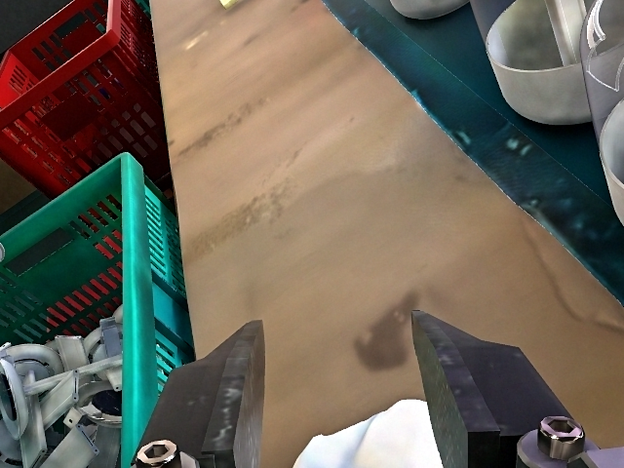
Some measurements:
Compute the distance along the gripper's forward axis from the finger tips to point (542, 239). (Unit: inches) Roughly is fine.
15 inches
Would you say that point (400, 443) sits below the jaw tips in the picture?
yes
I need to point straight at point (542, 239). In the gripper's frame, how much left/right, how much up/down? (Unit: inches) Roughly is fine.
right 8 inches; down 3 inches
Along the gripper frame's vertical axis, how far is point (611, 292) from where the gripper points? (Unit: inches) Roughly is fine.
down 4 inches
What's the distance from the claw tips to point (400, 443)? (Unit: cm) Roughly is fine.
33 centimeters
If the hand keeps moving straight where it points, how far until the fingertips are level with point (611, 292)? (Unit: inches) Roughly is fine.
12 inches
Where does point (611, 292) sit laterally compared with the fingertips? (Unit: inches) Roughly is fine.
right 9 inches
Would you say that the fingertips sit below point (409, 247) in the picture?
yes
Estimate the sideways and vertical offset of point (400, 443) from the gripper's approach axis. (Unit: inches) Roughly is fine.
right 2 inches; down 8 inches
